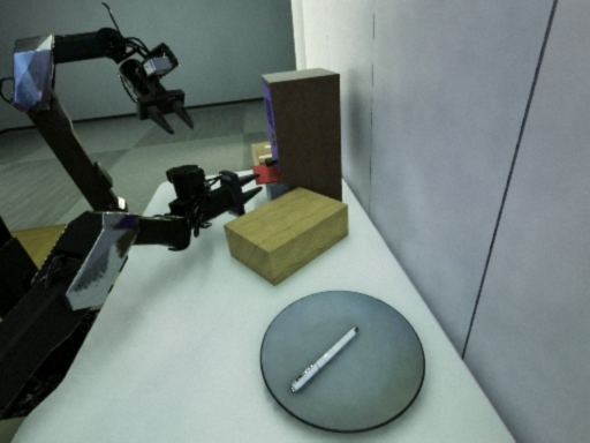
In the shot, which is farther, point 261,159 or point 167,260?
point 261,159

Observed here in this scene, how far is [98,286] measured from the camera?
44.4 centimetres

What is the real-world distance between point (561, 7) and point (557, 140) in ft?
0.31

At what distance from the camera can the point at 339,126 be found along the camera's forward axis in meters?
0.73

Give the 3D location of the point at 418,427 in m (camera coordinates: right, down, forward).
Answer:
(0.145, 0.240, 0.377)

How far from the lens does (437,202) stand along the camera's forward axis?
45.1cm

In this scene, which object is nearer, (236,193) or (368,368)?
(368,368)

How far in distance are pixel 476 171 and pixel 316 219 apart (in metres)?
0.33

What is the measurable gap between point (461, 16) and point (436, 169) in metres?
0.18

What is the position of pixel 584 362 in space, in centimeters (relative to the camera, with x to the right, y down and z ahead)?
(23.0, 11.2, 25.7)

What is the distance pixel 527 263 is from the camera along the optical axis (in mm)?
301

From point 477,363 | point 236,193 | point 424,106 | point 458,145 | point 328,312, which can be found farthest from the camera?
point 236,193

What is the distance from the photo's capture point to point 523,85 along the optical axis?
0.28 meters

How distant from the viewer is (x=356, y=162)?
2.725 feet

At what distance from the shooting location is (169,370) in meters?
0.47

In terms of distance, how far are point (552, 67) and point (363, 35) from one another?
1.564ft

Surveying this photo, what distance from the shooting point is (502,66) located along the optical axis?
11.64 inches
